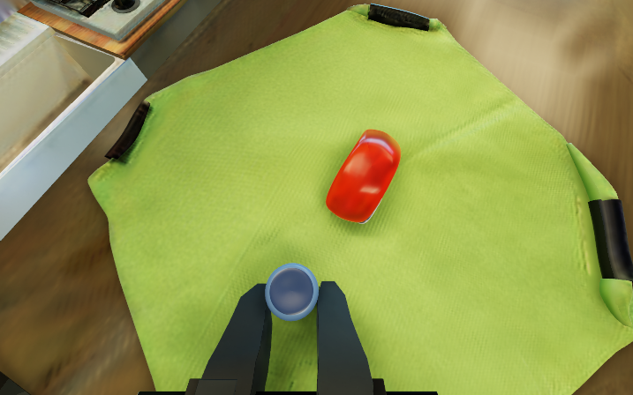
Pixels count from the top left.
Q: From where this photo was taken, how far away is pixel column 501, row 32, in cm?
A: 21.7 centimeters
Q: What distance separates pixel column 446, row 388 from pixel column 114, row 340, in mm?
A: 175 millimeters
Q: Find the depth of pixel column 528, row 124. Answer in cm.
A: 18.3 centimeters
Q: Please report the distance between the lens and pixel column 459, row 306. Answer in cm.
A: 14.3 centimeters
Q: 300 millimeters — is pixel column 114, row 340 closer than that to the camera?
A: Yes
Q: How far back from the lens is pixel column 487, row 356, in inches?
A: 5.3 inches
